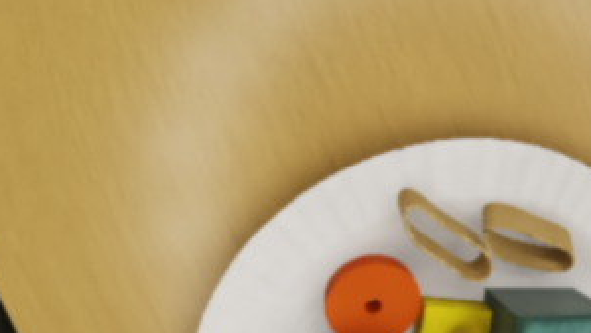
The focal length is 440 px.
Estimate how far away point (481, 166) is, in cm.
15.1
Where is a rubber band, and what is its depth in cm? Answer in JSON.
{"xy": [526, 219], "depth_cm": 15.4}
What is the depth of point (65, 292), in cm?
17.6
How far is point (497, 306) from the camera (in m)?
0.156
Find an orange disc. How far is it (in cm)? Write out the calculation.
Pixel: (351, 292)
Edges: (325, 299), (421, 299)
Size in the image = 421 - 325 = 96 px
True size ~ 3.5 cm
Distance from the camera = focal length * true size / size in the image = 440 * 3.5 / 96 = 16.0 cm
